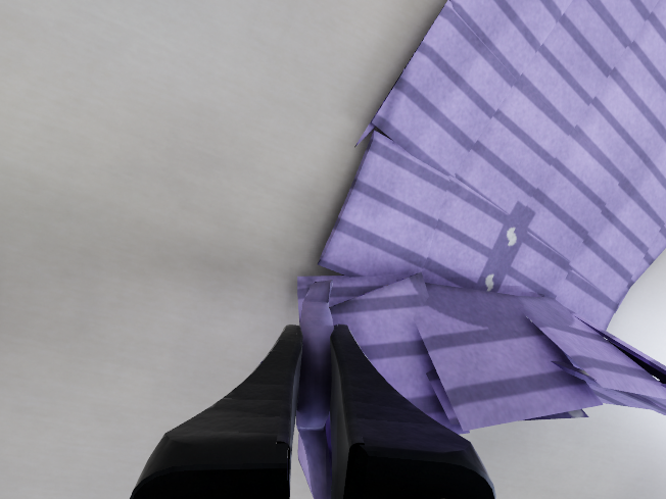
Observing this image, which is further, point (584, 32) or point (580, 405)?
point (584, 32)

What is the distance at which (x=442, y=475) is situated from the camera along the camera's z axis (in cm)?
5.5

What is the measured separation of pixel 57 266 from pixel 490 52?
0.281m

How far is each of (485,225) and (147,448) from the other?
25.0 cm

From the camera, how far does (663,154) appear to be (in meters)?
0.259

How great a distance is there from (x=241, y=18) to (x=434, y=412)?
0.226 m

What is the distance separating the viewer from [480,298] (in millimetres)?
191

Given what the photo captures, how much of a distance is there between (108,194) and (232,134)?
0.072 metres

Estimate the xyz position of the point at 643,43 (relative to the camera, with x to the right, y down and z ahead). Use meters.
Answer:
(0.226, -0.151, 0.242)

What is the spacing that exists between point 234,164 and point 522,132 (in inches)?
7.53

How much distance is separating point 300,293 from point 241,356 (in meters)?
0.054

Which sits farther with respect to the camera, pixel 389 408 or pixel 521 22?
pixel 521 22

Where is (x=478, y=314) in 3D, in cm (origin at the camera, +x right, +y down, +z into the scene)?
(8.0, 3.6, 18.3)

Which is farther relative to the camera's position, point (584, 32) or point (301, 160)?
point (584, 32)

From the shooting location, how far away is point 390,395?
0.079 m

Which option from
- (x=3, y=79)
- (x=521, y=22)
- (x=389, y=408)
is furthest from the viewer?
(x=521, y=22)

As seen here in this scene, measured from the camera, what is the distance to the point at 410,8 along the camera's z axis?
0.648ft

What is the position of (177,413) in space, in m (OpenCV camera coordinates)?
(-0.091, 0.095, 0.187)

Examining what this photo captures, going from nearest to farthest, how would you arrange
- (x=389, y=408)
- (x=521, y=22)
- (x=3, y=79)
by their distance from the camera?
(x=389, y=408) → (x=3, y=79) → (x=521, y=22)

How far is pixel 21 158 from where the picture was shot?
6.05 inches

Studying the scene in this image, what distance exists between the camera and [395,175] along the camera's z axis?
0.200 m

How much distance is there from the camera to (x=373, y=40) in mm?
194

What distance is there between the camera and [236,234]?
0.607 feet
